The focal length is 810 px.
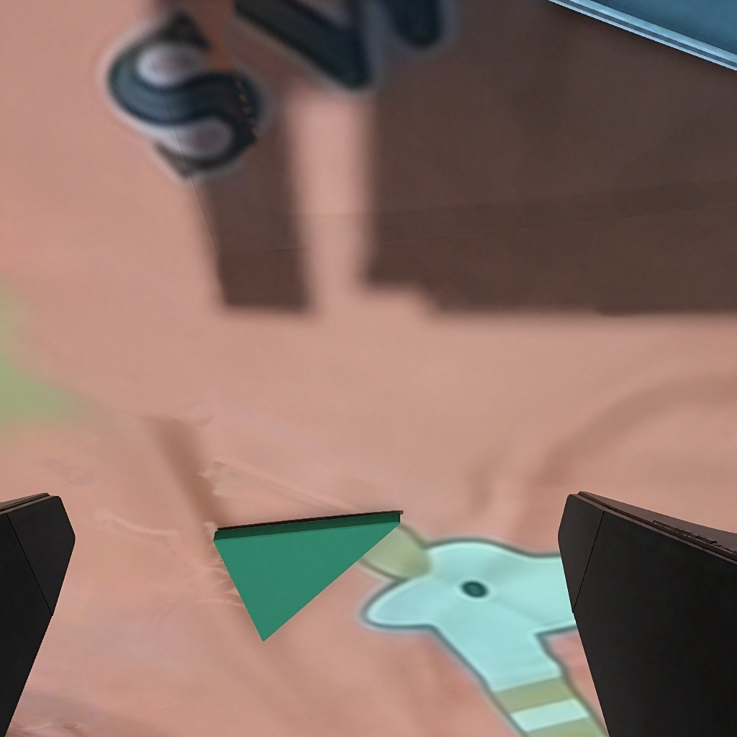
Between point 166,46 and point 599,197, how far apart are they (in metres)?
0.089

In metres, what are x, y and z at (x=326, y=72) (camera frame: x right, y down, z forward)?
(-0.008, -0.054, 0.148)

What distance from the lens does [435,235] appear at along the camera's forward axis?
0.172 meters

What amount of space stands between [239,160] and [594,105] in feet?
0.228

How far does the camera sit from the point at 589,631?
11.9cm

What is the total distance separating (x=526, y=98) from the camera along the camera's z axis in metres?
0.152

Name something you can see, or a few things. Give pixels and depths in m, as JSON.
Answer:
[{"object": "green triangle tile", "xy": [322, 548], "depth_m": 0.248}]

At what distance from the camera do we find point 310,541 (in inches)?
9.69

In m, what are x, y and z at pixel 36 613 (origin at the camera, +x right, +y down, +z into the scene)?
(-0.050, 0.037, 0.121)

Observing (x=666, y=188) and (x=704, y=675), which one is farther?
(x=666, y=188)

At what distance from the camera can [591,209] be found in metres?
0.168

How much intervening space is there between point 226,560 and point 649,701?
17.6 cm

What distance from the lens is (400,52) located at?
146 millimetres

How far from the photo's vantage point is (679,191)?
6.51 inches

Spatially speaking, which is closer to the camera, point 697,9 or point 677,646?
point 677,646

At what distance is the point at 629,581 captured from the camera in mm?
102

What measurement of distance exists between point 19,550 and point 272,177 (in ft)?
0.281

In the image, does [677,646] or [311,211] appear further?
[311,211]
